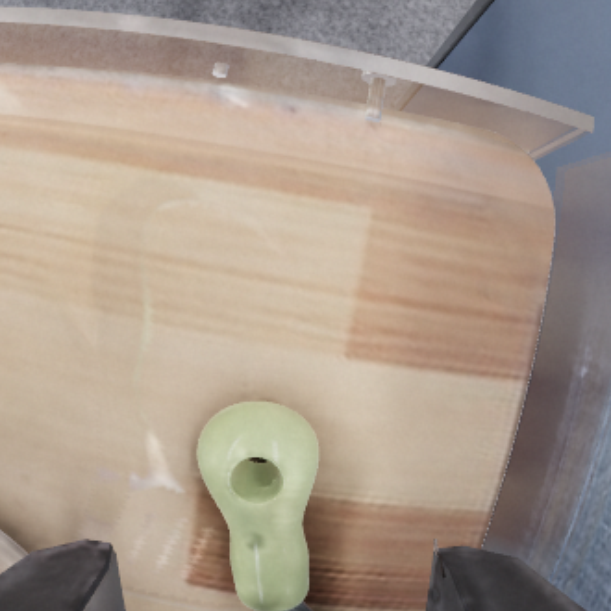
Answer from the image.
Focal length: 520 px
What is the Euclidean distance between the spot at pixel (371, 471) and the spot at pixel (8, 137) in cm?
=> 10.6 cm
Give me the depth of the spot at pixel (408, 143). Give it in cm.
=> 9.9 cm
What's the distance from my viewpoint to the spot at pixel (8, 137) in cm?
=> 9.5 cm
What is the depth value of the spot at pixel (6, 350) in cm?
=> 10.0 cm
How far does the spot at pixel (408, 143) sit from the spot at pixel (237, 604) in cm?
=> 11.0 cm
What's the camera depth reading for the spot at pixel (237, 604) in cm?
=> 10.9 cm
